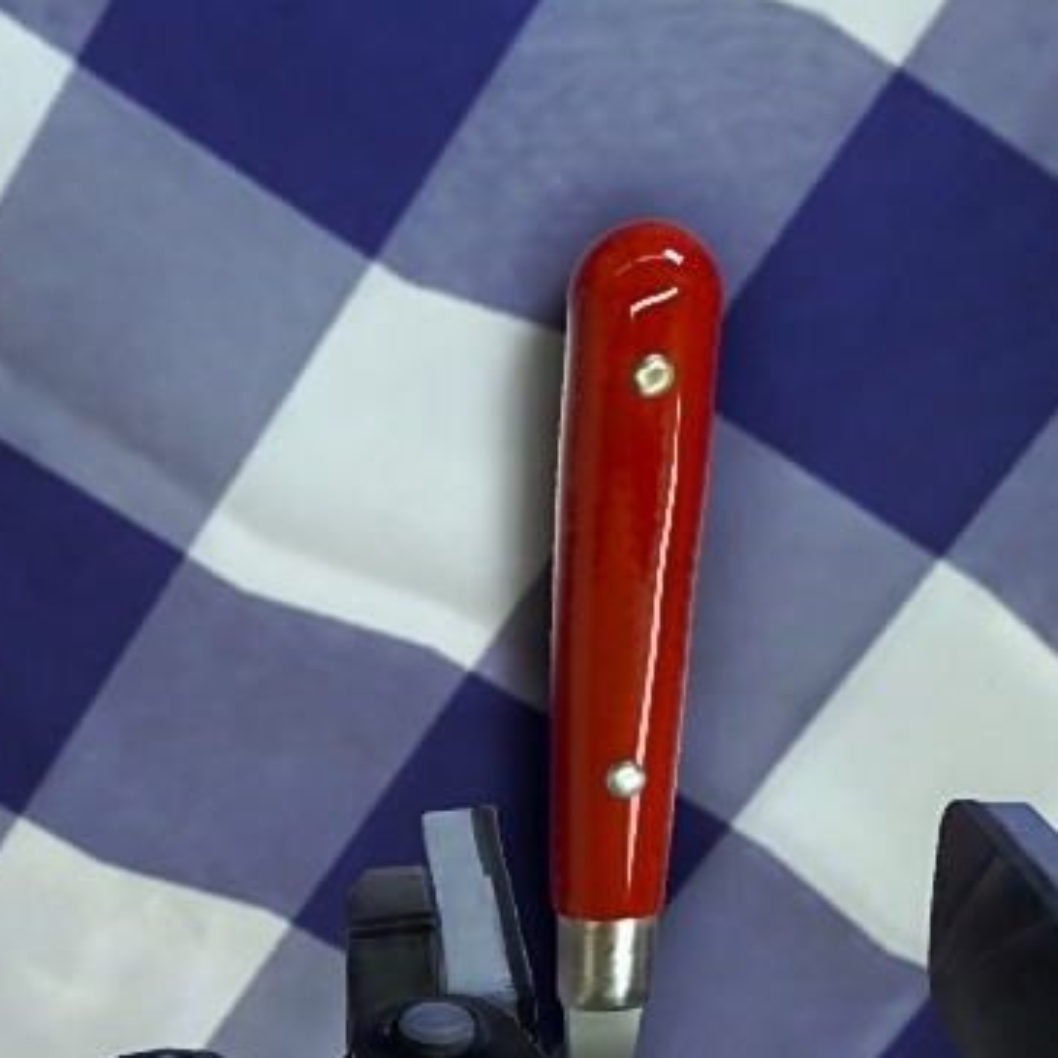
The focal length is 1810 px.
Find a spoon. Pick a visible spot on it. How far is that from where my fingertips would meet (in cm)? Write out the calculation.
Where the fingertips would meet: at (706, 890), depth ≈ 16.8 cm
Spoon: at (632, 507), depth ≈ 21.2 cm
Forward = object depth - fingertip depth = 21.2 - 16.8 = 4.4 cm
Right of the fingertips ≈ 0.1 cm
Down from the fingertips ≈ -4.0 cm
Straight-line distance = √(forward² + right² + down²) = √(4.4² + 0.1² + (-4.0)²) = 5.9 cm
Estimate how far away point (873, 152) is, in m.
0.209
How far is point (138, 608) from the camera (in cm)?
22.9
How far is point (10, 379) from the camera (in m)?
0.218
